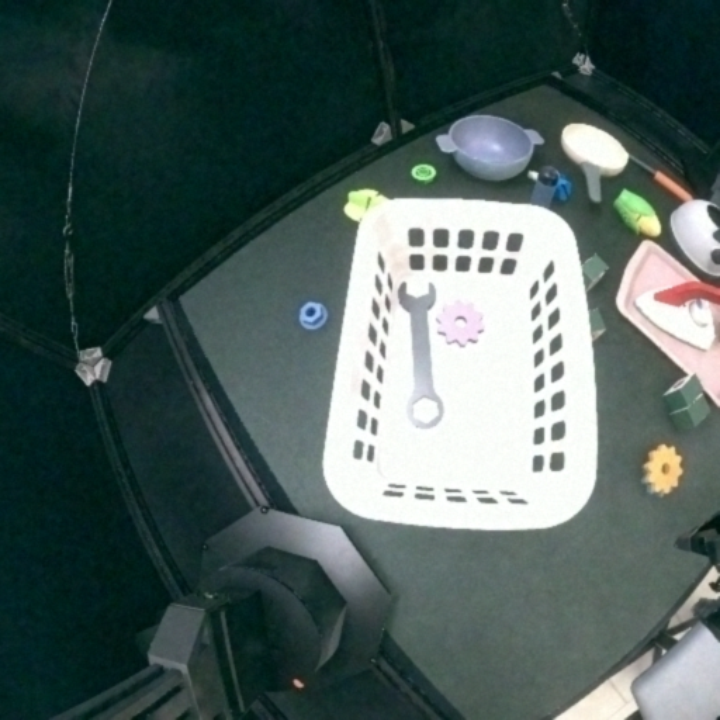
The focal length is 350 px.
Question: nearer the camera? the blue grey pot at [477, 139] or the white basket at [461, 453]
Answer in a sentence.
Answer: Looking at the blue grey pot at [477, 139] and the white basket at [461, 453], the camera sits closer to the white basket.

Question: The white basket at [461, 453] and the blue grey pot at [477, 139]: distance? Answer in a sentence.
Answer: The estimated distance from the blue grey pot at [477, 139] to the white basket at [461, 453] is 453 mm.

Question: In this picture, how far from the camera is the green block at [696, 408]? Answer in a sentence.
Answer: In camera coordinates, the green block at [696, 408] has a depth of 255 mm.

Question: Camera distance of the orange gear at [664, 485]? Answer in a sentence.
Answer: The image puts the orange gear at [664, 485] at a depth of 254 mm.

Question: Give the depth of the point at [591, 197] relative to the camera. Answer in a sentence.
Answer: Judging by eye, the point at [591, 197] is 357 mm from the camera.

